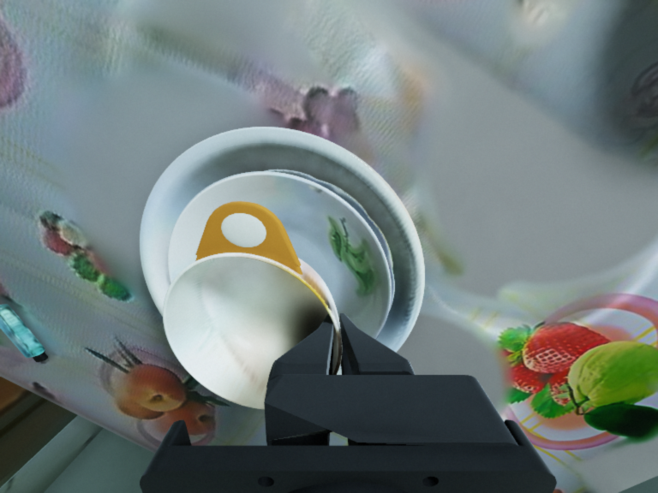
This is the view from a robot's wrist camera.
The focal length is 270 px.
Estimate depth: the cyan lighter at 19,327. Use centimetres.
28.8
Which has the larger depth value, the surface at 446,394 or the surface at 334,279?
surface at 334,279
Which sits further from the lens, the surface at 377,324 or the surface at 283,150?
surface at 377,324
